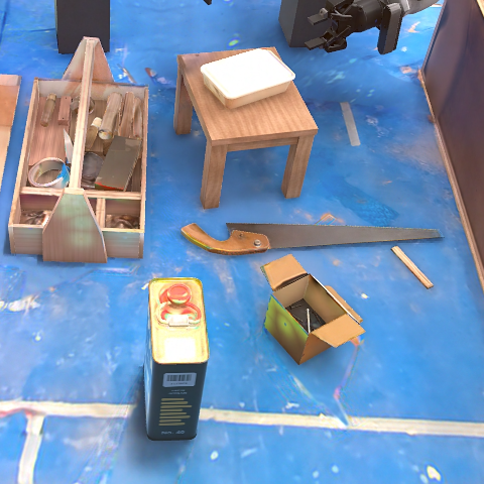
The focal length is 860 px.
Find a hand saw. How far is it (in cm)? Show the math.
Location: (279, 238)
Opposite edges: (186, 238), (426, 238)
Apparent size = 426 - 186 = 240 px
Real size: about 52.1 cm
Distance = focal length * real size / apparent size = 860 * 52.1 / 240 = 186.7 cm
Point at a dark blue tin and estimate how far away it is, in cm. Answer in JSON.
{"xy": [173, 335], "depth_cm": 134.2}
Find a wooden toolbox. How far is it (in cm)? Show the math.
Location: (55, 239)
Opposite edges: (22, 147), (147, 152)
Apparent size = sqrt((147 - 22)^2 + (152 - 147)^2) = 125 px
Real size: about 26.6 cm
Distance = focal length * real size / apparent size = 860 * 26.6 / 125 = 183.0 cm
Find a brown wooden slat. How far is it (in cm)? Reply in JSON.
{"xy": [2, 105], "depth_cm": 201.8}
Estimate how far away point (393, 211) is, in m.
1.916
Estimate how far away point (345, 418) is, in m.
1.539
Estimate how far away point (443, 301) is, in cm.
174.9
